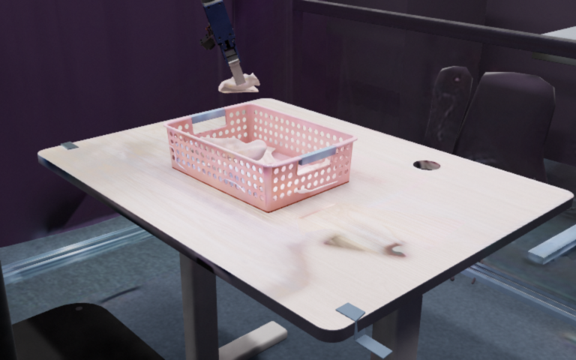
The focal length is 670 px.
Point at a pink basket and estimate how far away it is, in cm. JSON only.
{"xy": [290, 166], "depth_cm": 121.4}
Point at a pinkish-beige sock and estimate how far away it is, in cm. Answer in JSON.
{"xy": [251, 79], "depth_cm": 147.2}
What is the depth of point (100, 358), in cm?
108.3
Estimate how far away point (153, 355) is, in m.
1.091
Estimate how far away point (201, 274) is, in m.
1.499
